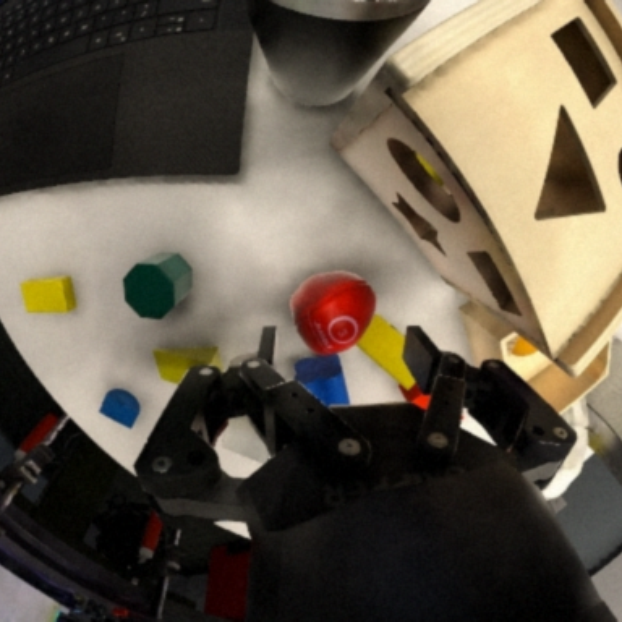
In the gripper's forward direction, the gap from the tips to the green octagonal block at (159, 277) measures 2.0 centimetres.
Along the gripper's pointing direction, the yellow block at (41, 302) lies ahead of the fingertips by 4.5 centimetres.
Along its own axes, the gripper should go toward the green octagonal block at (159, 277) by 11.1 centimetres left and 3.0 centimetres up.
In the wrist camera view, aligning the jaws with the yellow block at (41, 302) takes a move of 25.3 centimetres left and 0.7 centimetres up.
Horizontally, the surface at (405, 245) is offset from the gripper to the right.
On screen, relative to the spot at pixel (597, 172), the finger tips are lower.
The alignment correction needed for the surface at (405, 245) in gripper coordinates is 5.6 centimetres right and 4.3 centimetres up.
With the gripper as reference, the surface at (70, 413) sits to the left.
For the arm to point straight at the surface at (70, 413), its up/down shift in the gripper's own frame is 13.4 centimetres down.
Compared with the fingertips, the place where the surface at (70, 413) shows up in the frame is lower.
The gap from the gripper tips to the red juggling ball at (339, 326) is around 0.7 centimetres.
